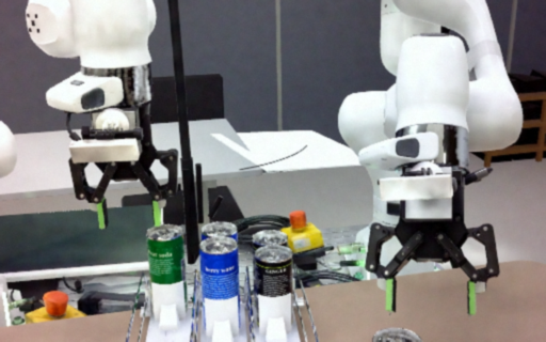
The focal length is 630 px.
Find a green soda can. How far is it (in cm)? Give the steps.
Location: (164, 247)
Edge pixels: (149, 270), (185, 267)
Size in pixels = sqrt((185 - 149)^2 + (270 - 267)^2) = 36 px
Physical size: about 5.1 cm
Depth = focal length * physical size / size in pixels = 630 * 5.1 / 36 = 89.2 cm
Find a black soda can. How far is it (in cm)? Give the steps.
Location: (266, 264)
Edge pixels: (256, 285), (293, 285)
Size in pixels = 293 - 256 = 37 px
Physical size: about 5.1 cm
Depth = focal length * physical size / size in pixels = 630 * 5.1 / 37 = 86.8 cm
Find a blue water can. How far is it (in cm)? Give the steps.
Location: (213, 281)
Edge pixels: (201, 283), (238, 281)
Size in pixels = sqrt((238 - 201)^2 + (283 - 281)^2) = 37 px
Physical size: about 5.0 cm
Depth = focal length * physical size / size in pixels = 630 * 5.0 / 37 = 85.1 cm
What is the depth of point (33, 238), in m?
1.43
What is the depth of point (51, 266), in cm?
130.7
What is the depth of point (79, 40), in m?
0.77
